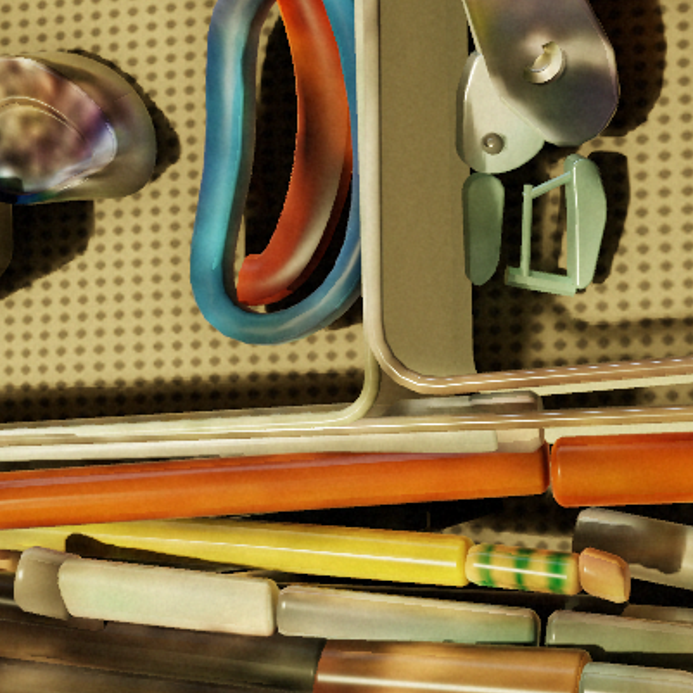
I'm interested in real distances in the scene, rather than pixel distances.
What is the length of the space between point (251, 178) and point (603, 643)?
105 mm

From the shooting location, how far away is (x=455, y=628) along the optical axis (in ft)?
0.91

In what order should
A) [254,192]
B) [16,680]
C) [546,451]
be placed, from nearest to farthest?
[546,451], [16,680], [254,192]

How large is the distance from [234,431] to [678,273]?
0.256 feet

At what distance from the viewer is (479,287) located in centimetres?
31.3

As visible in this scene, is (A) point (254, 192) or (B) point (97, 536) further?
(A) point (254, 192)

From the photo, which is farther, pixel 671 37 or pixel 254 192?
pixel 254 192

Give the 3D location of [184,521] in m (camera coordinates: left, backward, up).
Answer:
(0.025, -0.290, -0.027)

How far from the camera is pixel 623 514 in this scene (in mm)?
291

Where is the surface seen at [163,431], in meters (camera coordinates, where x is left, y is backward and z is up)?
(0.027, -0.281, -0.013)

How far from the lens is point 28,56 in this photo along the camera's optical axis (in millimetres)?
327

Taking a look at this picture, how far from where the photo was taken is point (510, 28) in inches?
11.34

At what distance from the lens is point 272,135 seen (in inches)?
12.84

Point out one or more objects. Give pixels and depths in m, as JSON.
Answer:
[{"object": "orange felt pen", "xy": [648, 460], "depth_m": 0.274}]

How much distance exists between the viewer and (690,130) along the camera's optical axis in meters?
0.30

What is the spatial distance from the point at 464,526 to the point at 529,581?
1.59 inches

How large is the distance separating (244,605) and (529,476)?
0.05 m

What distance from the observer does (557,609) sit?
0.929 feet
